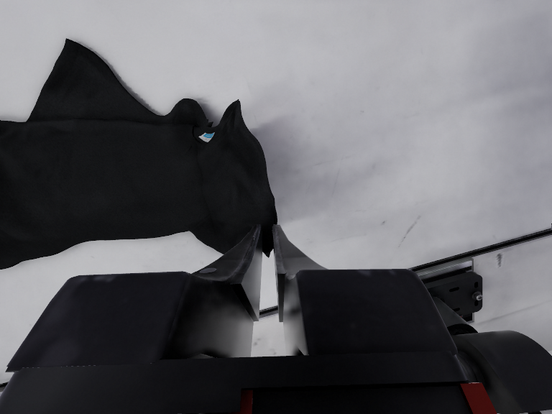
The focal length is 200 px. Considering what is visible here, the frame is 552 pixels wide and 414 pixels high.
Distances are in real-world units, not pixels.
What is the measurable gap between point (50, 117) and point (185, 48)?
176 mm

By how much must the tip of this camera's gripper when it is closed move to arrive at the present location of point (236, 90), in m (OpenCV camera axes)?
(-0.041, -0.151, 0.104)

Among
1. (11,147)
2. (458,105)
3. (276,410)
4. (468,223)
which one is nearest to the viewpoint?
(276,410)

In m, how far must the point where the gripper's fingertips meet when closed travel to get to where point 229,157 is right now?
0.081

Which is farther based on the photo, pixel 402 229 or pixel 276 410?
pixel 402 229

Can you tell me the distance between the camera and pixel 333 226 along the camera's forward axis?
30.3cm

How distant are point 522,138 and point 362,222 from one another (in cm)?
24.8

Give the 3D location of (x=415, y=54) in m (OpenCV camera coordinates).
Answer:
(0.170, -0.185, 0.249)

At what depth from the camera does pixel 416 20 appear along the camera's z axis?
0.239 m

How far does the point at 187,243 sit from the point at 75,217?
0.446 feet

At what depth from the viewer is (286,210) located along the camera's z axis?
11.49 inches

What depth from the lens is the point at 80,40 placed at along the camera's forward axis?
22.3 centimetres

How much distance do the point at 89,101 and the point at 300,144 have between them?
25.0cm

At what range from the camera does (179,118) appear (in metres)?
0.239

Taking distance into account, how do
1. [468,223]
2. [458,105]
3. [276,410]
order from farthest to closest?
[468,223] > [458,105] > [276,410]

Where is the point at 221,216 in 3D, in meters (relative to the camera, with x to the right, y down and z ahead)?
(-0.063, 0.011, 0.234)

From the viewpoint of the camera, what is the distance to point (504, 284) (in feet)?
1.132

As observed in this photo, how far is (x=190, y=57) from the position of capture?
9.22 inches

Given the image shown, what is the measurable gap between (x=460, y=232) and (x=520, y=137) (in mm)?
151

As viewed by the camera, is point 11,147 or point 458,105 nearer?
point 11,147

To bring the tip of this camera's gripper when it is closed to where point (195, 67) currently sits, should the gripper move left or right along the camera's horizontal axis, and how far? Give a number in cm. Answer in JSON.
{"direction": "left", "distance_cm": 8.6}

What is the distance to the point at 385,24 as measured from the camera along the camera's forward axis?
0.238 m

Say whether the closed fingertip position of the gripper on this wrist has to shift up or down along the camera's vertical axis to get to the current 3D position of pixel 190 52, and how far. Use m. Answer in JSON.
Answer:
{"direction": "up", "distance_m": 0.186}

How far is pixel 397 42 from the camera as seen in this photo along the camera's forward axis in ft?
0.801

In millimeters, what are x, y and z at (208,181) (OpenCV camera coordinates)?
(-76, -29, 232)

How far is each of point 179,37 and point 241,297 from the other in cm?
28.7
